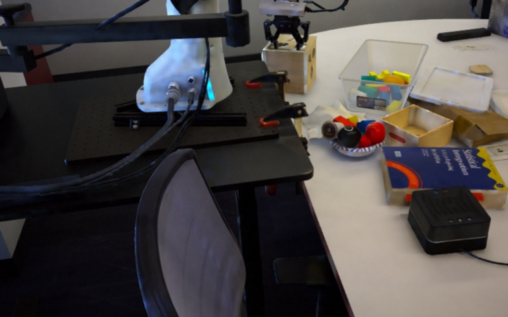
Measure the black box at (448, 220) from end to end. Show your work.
True size ≈ 15.4 cm
Opposite edges: (409, 224), (489, 216)
Size in the image = sqrt((489 - 409)^2 + (224 - 216)^2) = 80 px
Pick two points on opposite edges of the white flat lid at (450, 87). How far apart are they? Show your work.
True size ≈ 20.3 cm
Opposite edges: (418, 80), (490, 97)
Size in the image = sqrt((490 - 418)^2 + (97 - 80)^2) = 74 px
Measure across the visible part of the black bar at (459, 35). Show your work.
True size ≈ 20.8 cm
Opposite edges: (436, 38), (490, 31)
Size in the image = sqrt((490 - 436)^2 + (38 - 31)^2) = 54 px
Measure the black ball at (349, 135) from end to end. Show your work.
True size ≈ 5.6 cm
Opposite edges: (341, 144), (357, 128)
Size in the image = sqrt((357 - 341)^2 + (144 - 128)^2) = 23 px
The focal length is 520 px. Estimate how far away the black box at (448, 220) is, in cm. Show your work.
Depth = focal length * true size / size in the image = 520 * 15.4 / 80 = 100.1 cm
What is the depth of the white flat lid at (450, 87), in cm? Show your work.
Depth = focal length * true size / size in the image = 520 * 20.3 / 74 = 142.6 cm
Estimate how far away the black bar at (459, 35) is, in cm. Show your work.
Depth = focal length * true size / size in the image = 520 * 20.8 / 54 = 200.3 cm
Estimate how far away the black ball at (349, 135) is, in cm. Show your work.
Depth = focal length * true size / size in the image = 520 * 5.6 / 23 = 126.6 cm
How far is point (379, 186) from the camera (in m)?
1.220
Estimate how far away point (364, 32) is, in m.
2.130
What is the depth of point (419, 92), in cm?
145.1
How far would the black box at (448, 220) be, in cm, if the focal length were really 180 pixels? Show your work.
Depth = focal length * true size / size in the image = 180 * 15.4 / 80 = 34.6 cm
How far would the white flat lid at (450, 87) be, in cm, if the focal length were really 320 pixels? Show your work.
Depth = focal length * true size / size in the image = 320 * 20.3 / 74 = 87.8 cm
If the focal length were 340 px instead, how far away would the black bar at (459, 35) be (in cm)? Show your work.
Depth = focal length * true size / size in the image = 340 * 20.8 / 54 = 131.0 cm
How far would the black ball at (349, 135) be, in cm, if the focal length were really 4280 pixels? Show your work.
Depth = focal length * true size / size in the image = 4280 * 5.6 / 23 = 1042.1 cm
